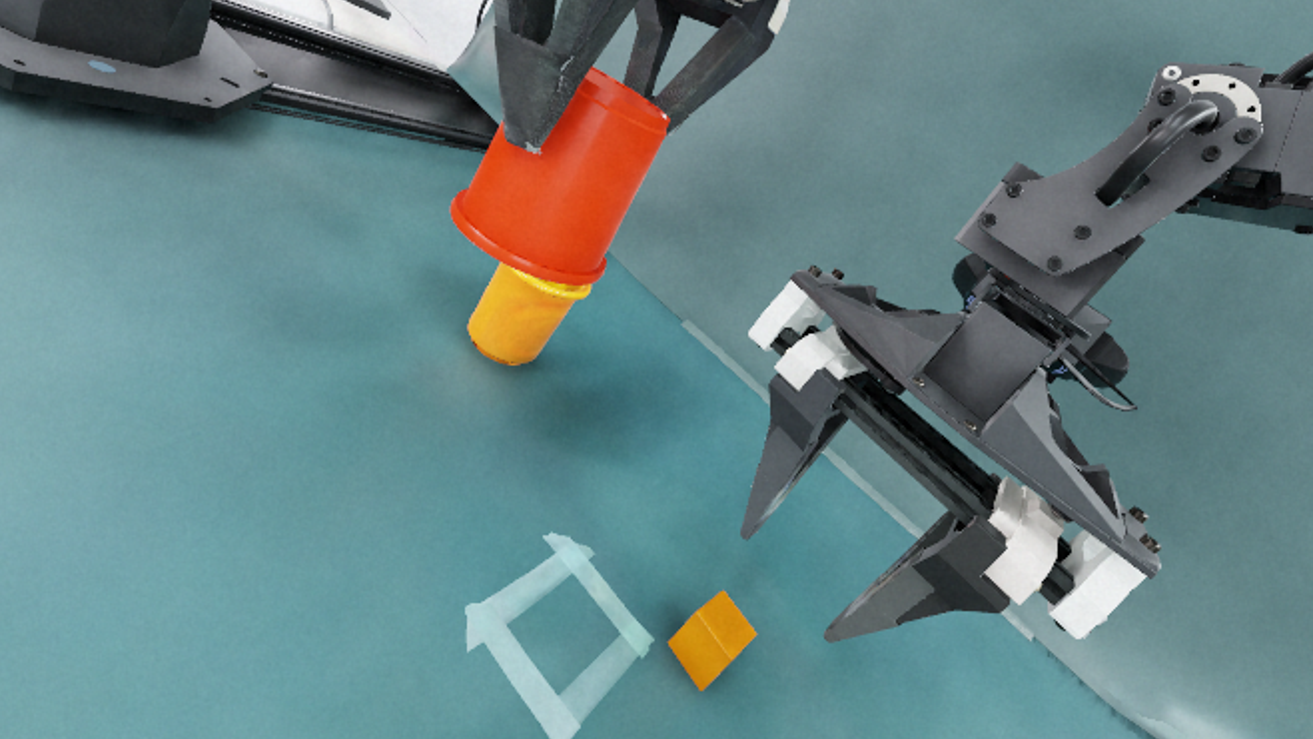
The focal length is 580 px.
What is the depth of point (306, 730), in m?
0.17
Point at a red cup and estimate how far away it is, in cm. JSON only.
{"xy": [563, 230], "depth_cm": 20.5}
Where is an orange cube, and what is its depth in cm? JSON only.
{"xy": [705, 646], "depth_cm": 26.0}
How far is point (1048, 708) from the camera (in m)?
0.41
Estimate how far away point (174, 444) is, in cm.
21.5
